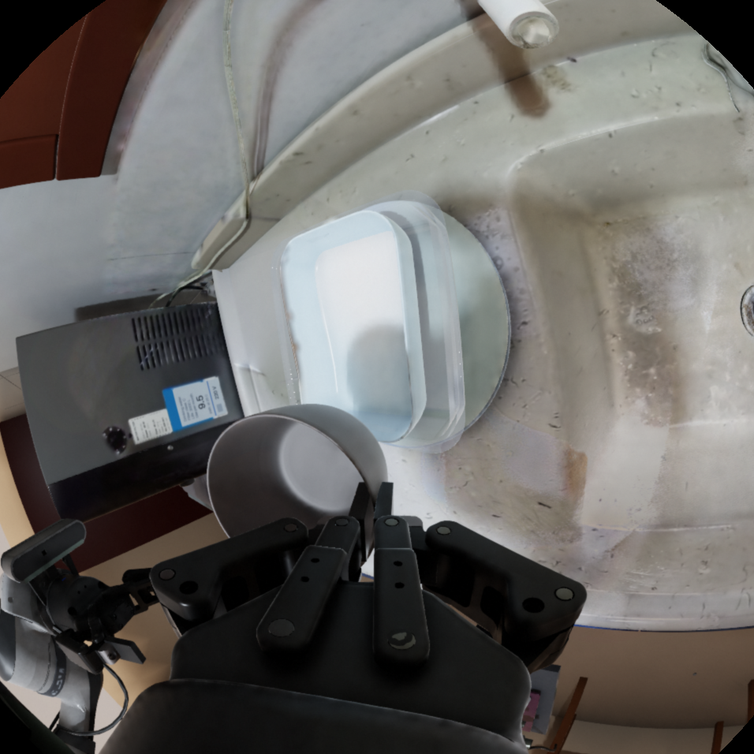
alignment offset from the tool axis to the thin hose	Left by 12.0 centimetres, up by 27.2 centimetres
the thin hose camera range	18.6 centimetres
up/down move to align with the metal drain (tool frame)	Up by 12.3 centimetres
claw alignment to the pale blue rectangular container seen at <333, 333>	Left by 6.2 centimetres, up by 8.6 centimetres
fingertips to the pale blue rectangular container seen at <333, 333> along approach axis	20.2 centimetres
